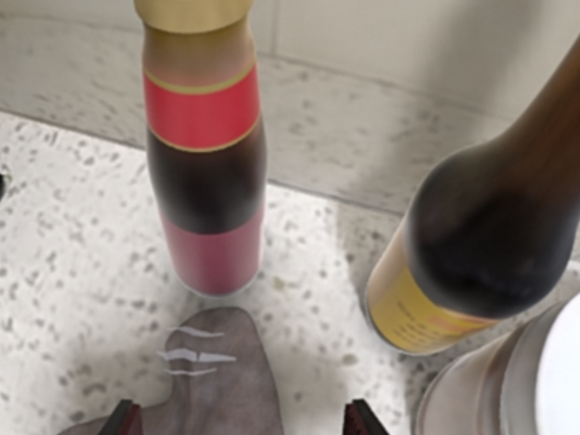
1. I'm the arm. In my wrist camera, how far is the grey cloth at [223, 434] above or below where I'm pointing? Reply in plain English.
It's 2.9cm down.
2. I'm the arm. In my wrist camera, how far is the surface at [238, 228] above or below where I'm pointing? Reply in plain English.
It's 7.3cm up.
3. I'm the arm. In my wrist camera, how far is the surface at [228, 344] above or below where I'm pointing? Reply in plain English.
It's 0.6cm up.
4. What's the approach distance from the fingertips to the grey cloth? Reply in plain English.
Roughly 3.1cm.
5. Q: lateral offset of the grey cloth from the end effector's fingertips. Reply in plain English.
That's 0.8cm left.
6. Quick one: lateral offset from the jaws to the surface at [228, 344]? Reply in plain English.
Estimate: 0.7cm left.
